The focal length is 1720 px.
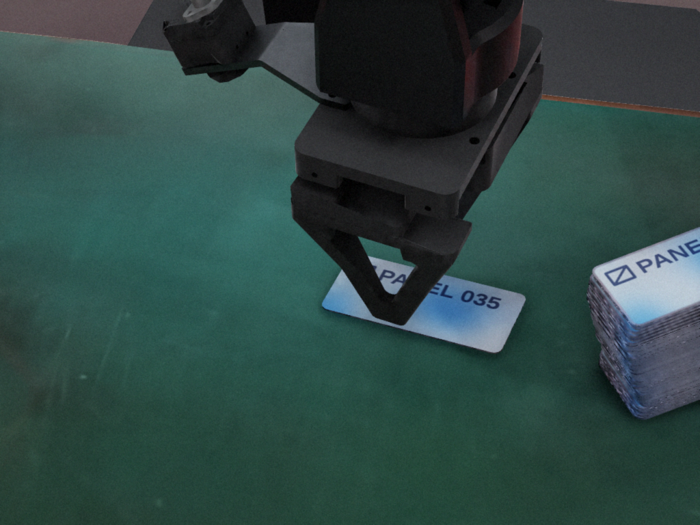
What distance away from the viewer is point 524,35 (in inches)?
26.54

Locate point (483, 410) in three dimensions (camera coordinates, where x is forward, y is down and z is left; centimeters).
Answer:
(70.1, 6.0, -5.5)

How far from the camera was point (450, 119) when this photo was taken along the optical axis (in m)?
0.606

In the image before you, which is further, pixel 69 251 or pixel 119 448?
pixel 69 251

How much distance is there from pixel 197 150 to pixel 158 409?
0.163 metres

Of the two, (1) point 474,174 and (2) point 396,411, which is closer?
(1) point 474,174

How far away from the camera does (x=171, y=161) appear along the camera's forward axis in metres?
0.826

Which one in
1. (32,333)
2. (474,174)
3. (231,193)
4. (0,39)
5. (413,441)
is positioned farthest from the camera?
(0,39)

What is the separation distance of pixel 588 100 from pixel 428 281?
0.214 metres

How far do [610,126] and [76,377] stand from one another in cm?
28.0

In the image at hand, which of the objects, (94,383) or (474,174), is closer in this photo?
(474,174)

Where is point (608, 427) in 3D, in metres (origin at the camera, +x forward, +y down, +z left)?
(0.689, 0.066, -0.104)

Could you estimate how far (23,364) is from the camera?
0.740 metres

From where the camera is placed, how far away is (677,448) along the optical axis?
67.9 cm

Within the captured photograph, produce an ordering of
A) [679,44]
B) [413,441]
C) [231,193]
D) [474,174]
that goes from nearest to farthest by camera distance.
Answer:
1. [474,174]
2. [413,441]
3. [231,193]
4. [679,44]

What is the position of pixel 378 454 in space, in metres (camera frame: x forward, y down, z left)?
(0.689, 0.077, -0.011)

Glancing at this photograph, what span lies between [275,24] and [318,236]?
0.287 feet

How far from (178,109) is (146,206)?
7.0 centimetres

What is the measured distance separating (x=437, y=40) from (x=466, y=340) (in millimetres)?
181

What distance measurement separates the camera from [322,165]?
629 millimetres

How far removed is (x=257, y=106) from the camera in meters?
0.850

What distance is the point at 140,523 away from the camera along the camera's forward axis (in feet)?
2.213

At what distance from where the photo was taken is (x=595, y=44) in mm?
1655
